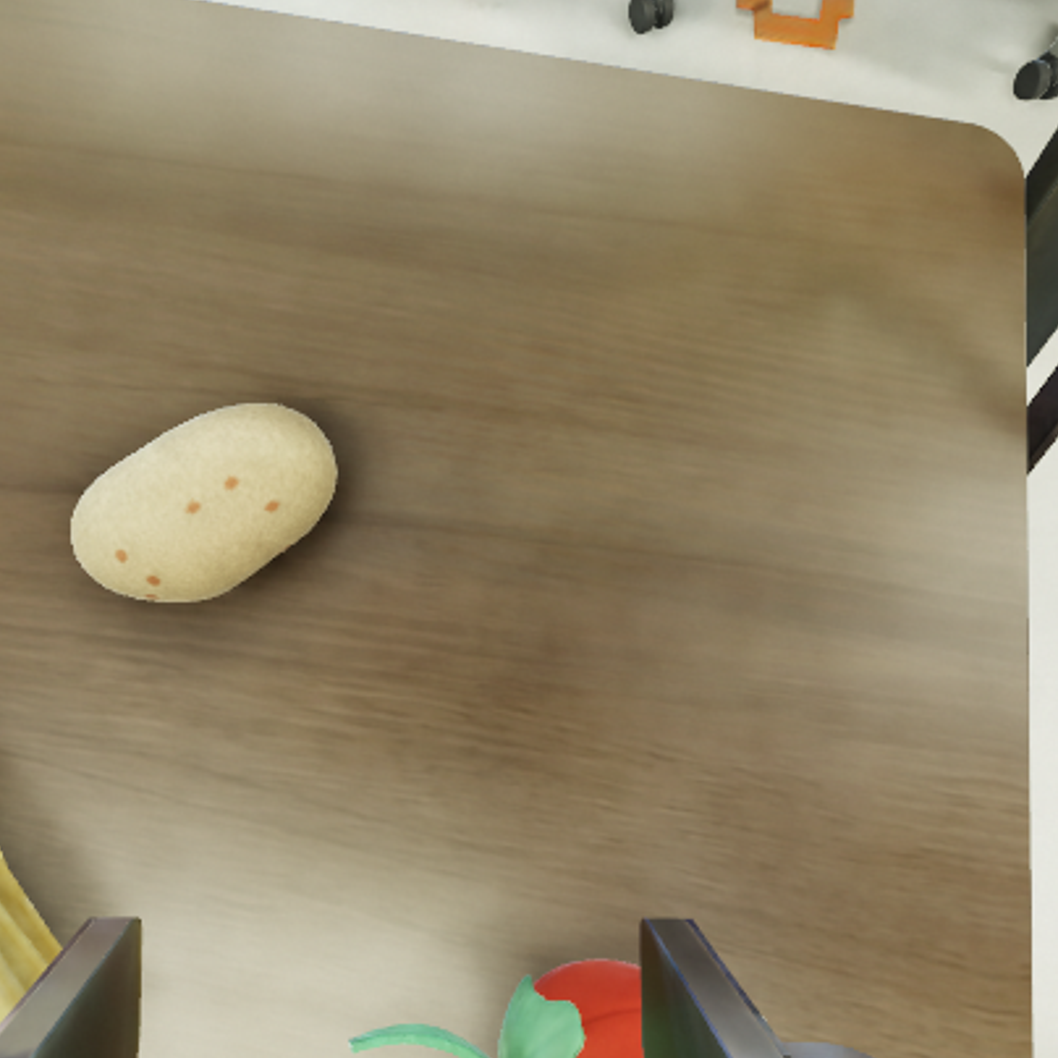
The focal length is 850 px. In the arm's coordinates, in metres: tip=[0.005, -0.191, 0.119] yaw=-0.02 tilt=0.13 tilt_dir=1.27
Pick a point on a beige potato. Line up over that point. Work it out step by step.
Beige potato: pixel (187, 509)
Going straight down, the gripper lands at: (391, 846)
Gap right in the image ≈ -0.046 m
Gap up in the image ≈ 0.077 m
Image right, in the arm's axes = (cos(yaw), sin(yaw)) = (cos(-0.02), sin(-0.02)) = (1.000, -0.020)
Image up, in the arm's axes = (-sin(yaw), cos(yaw)) = (0.020, 1.000)
Move = gap right · image right + gap up · image up = -0.046 · (1.000, -0.020) + 0.077 · (0.020, 1.000) = (-0.044, 0.078) m
Target = tip + move = (0.005, -0.191) + (-0.044, 0.078) = (-0.039, -0.113) m
Distance to move = √((-0.044)² + 0.078²) = 0.090 m
Lined up already (within 0.02 m)? 0.090 ≥ 0.02, so no
